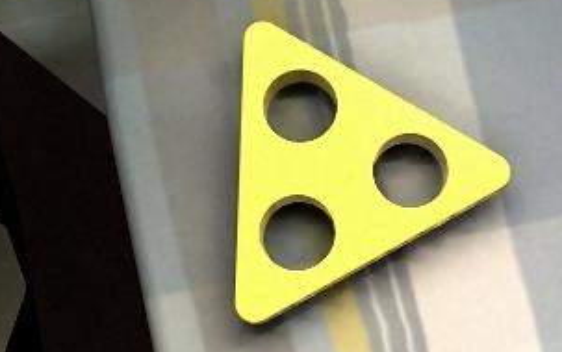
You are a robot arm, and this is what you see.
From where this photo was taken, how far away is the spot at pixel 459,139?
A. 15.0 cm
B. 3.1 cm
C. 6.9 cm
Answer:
A
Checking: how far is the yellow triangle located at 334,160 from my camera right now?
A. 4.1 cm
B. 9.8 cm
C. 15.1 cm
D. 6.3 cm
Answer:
C
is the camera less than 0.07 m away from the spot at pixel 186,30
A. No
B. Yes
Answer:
A
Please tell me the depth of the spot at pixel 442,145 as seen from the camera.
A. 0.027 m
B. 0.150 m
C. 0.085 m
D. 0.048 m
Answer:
B
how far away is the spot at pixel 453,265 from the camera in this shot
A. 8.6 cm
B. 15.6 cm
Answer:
B
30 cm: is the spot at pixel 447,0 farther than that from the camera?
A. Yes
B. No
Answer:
B
